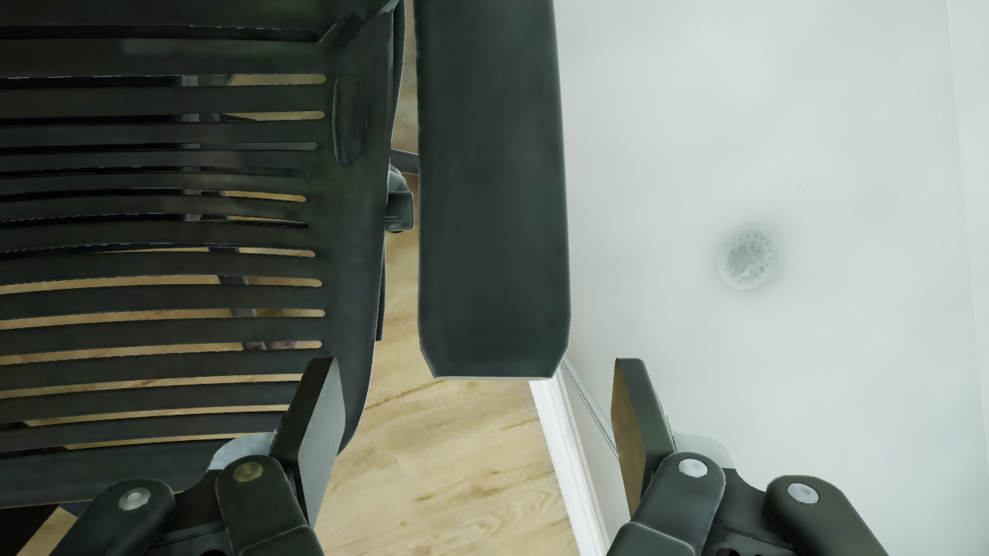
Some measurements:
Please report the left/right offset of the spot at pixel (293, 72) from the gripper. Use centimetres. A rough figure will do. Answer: Left: 14 cm.
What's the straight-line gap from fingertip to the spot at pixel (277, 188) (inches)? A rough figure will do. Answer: 15 in.
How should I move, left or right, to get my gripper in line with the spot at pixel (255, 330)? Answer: Left.
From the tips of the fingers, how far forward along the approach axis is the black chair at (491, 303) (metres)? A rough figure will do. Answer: 0.03 m.
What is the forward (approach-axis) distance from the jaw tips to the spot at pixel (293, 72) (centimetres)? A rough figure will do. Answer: 35 cm.
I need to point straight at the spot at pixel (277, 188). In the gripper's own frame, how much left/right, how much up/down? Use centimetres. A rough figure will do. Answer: Left: 16 cm, down: 7 cm.
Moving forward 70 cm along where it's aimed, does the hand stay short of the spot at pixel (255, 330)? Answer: No.
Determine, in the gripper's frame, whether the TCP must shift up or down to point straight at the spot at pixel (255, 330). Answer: Down.
